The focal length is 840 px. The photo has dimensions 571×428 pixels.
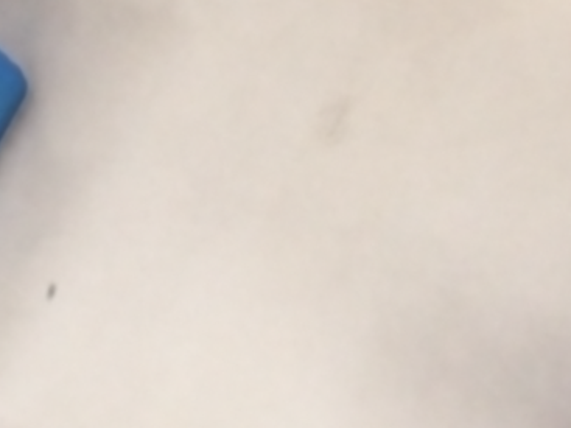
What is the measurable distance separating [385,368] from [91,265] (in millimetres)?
166

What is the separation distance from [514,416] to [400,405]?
0.123 ft

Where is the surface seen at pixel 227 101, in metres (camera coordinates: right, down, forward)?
(-0.026, -0.050, 0.379)

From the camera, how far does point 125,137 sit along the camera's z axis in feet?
1.350

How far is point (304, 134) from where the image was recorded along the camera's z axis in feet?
1.136

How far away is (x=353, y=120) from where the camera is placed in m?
0.334

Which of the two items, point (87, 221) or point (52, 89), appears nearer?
point (87, 221)

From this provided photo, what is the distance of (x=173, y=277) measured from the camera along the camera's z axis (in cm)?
35.9

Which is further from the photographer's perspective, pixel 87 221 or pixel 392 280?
pixel 87 221

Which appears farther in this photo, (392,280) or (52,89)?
(52,89)

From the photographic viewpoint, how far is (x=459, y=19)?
0.324 metres

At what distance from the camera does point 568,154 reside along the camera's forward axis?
0.919 feet

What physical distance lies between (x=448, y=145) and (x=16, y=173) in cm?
25.5

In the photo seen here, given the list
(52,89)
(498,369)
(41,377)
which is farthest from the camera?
(52,89)

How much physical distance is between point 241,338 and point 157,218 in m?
0.080

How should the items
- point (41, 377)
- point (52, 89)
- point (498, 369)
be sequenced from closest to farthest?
point (498, 369)
point (41, 377)
point (52, 89)

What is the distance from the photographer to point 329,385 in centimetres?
29.7

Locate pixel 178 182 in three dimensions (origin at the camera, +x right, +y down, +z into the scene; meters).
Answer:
(-0.049, -0.014, 0.378)

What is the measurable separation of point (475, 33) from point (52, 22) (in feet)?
0.896

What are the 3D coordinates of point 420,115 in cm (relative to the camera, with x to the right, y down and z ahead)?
(4.9, -3.6, 31.8)

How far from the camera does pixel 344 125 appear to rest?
33.6 cm

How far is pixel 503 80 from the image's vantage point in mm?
304

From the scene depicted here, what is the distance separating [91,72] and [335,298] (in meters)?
0.214
